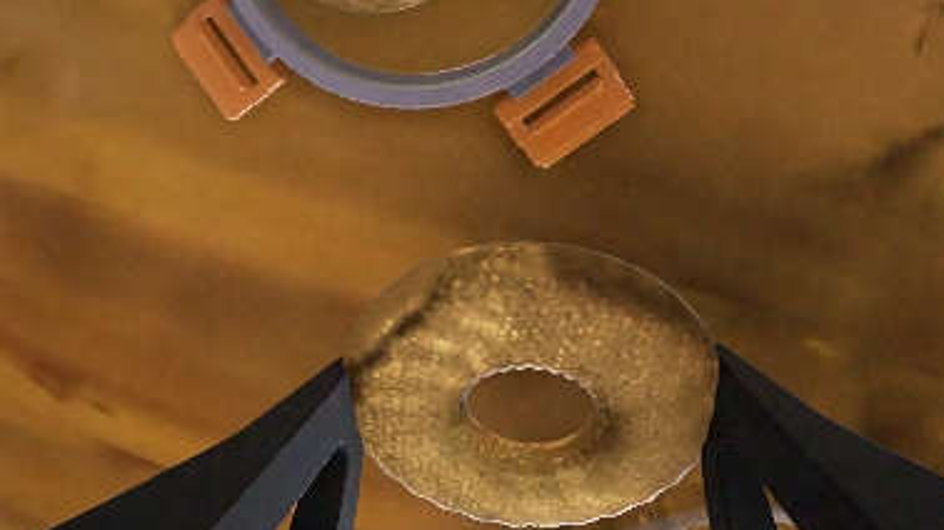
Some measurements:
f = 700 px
Is the ring biscuits near 658,396 small enough across to fit a 3 centimeters opening? Nope
